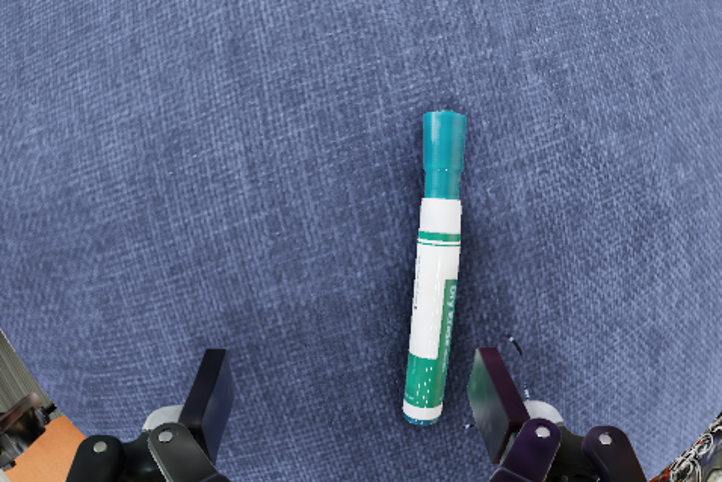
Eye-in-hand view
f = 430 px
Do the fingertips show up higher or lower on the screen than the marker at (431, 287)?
The fingertips are lower in the photo.
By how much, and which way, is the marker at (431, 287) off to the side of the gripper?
Estimate: 3.2 cm right.
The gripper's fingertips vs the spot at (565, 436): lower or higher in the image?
The gripper's fingertips are higher in the image.
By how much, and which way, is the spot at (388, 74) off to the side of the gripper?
Estimate: 1.7 cm right.
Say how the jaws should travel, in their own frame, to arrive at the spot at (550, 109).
Go 9.4 cm right, 8.6 cm up and 5.8 cm forward.
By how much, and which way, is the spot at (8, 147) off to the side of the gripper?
Estimate: 17.0 cm left.
